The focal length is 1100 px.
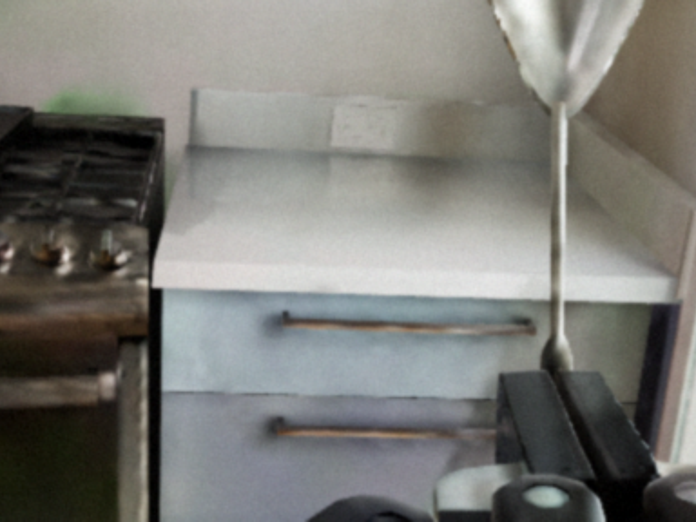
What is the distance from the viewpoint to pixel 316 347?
58.19 inches

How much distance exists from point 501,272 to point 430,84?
0.672 meters

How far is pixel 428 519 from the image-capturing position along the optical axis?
0.117m

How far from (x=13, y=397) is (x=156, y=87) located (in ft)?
2.622

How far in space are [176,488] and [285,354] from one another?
25.2 centimetres

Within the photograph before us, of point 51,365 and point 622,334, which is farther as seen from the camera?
point 622,334

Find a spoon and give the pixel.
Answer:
[546, 55]

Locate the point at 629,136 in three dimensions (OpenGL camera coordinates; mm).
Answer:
(452, 199, -1767)

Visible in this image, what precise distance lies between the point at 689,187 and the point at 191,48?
2.974 feet

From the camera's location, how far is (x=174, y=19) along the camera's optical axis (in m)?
1.929

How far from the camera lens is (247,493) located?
1543 mm

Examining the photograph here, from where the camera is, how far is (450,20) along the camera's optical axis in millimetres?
1984

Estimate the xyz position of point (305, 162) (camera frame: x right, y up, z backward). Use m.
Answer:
(-0.075, 0.174, -1.934)

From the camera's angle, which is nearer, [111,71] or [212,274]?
[212,274]

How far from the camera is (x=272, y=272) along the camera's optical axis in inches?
55.64

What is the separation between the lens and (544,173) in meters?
1.974

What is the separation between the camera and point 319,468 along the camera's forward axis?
1539 mm

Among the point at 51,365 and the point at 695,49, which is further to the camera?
the point at 695,49
